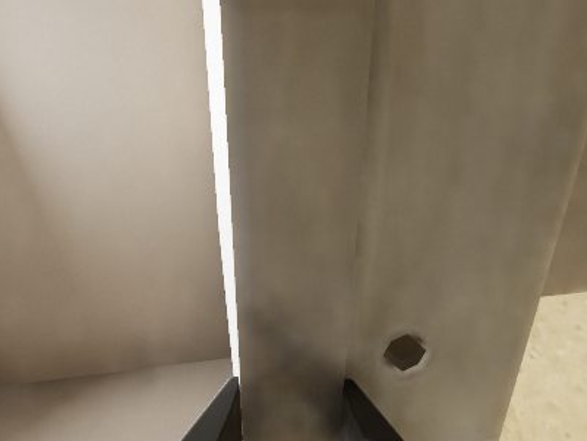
Q: Let me know the depth of pixel [530, 408].
a) 8.1 in b) 12.8 in
A: b
Q: Tell me the distance between the camera and the lid at [280, 175].
a) 2.9 in b) 5.3 in
A: a
Q: How far is pixel [416, 157] from where the picture was taken?
a) 3.2 in b) 0.9 in c) 6.1 in d) 1.7 in
A: a
Q: Which is the more faraway one, pixel [245, 377] or pixel [335, 79]?
a) pixel [335, 79] b) pixel [245, 377]
A: b
